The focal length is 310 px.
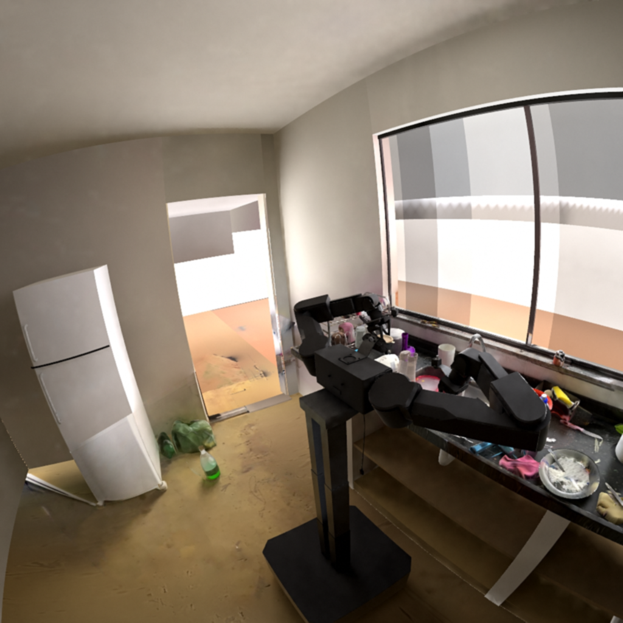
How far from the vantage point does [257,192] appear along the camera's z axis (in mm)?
2678

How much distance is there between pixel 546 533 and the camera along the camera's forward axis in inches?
27.81

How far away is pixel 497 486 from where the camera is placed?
1.26 metres

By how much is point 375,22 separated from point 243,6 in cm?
57.1

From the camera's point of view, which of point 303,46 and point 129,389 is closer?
point 303,46

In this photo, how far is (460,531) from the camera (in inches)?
53.68

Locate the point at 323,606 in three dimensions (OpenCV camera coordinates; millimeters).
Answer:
(56, 1338, 943)

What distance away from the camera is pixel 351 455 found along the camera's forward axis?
6.114 ft

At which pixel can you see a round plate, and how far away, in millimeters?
(574, 462), 639 millimeters

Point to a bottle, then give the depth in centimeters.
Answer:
(207, 463), 208.1 centimeters

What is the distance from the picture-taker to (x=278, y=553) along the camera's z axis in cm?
126.3

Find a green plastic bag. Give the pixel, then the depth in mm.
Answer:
(204, 439), 2475 mm

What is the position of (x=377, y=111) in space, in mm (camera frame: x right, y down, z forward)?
(386, -1173, 1516)

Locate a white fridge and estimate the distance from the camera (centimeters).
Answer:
(69, 326), 147.7 centimeters

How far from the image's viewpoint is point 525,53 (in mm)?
718

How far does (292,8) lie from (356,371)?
1387 mm

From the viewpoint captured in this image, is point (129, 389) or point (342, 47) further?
point (129, 389)

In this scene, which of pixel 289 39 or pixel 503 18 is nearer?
pixel 503 18

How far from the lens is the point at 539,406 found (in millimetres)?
500

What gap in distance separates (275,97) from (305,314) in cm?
153.5

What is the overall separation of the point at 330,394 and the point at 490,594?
1480mm

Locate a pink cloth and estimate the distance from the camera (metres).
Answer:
(525, 468), 0.691 metres
